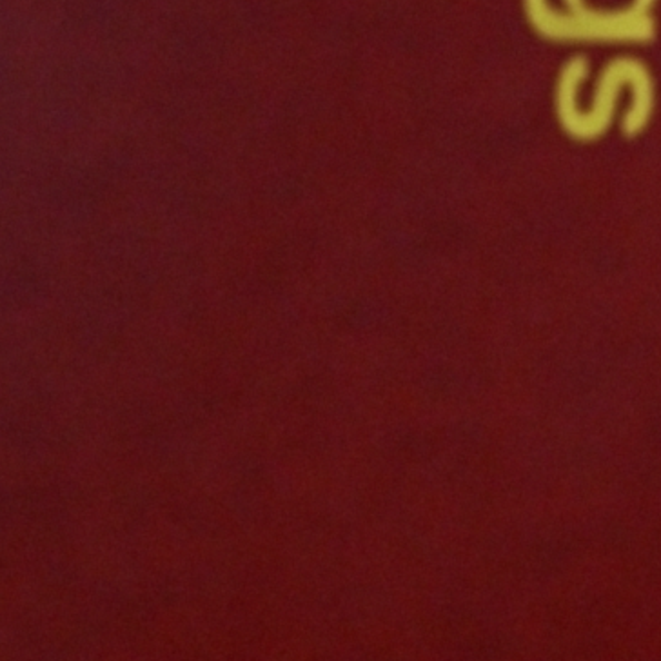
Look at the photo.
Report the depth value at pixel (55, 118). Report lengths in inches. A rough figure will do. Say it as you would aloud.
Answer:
Four inches.
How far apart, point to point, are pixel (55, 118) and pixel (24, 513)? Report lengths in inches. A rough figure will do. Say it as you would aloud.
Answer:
One inch.
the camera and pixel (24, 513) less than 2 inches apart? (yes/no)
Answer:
No.
